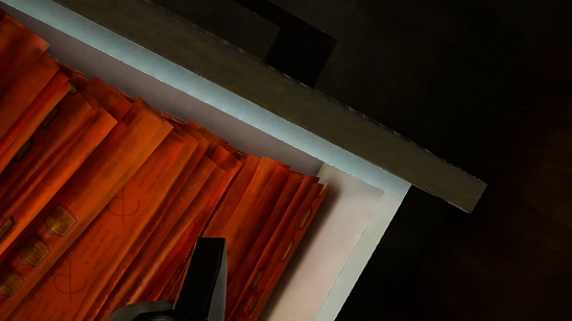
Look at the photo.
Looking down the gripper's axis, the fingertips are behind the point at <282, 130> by 20 cm.
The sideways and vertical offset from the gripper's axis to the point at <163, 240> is 10 cm left and 9 cm down.
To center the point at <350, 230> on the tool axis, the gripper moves 1 cm right and 8 cm down.
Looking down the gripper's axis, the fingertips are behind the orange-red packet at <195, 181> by 24 cm.
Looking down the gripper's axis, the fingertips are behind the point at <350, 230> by 22 cm.
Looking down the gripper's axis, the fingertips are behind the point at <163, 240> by 23 cm.
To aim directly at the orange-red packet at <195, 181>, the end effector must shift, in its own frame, down.
